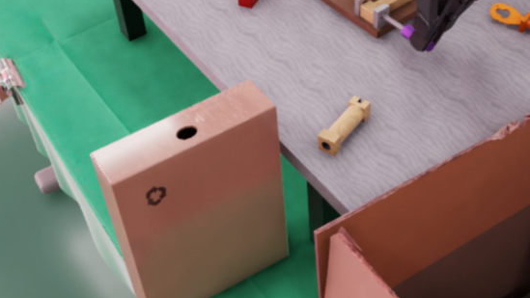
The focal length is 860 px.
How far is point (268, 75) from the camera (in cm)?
97.4
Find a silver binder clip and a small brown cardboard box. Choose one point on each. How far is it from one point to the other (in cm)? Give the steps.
Silver binder clip: pixel (11, 75), depth ≈ 126.5 cm
Small brown cardboard box: pixel (197, 226), depth ≈ 88.4 cm
Difference across the image ≈ 35.6 cm
Depth difference = 126.5 - 88.4 = 38.1 cm
Distance = sqrt(difference across the image^2 + depth difference^2) = sqrt(35.6^2 + 38.1^2) = 52.1 cm
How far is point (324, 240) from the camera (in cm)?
77.7
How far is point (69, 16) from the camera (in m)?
1.365
